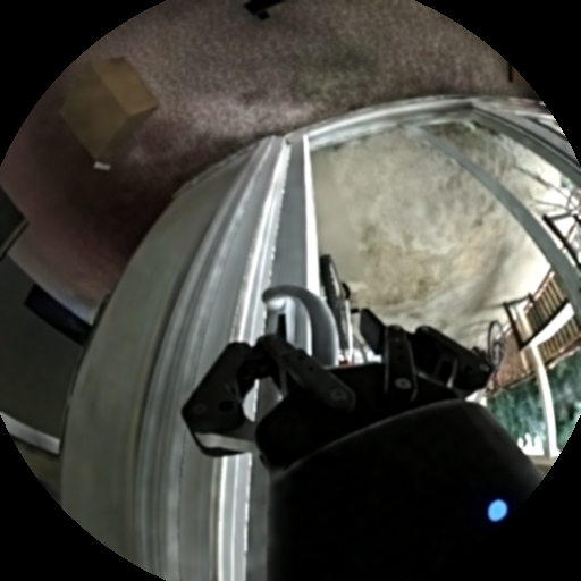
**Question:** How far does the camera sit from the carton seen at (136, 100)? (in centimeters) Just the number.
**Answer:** 50.2

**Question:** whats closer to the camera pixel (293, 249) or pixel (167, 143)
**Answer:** pixel (293, 249)

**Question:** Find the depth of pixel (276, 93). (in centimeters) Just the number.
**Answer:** 65.6

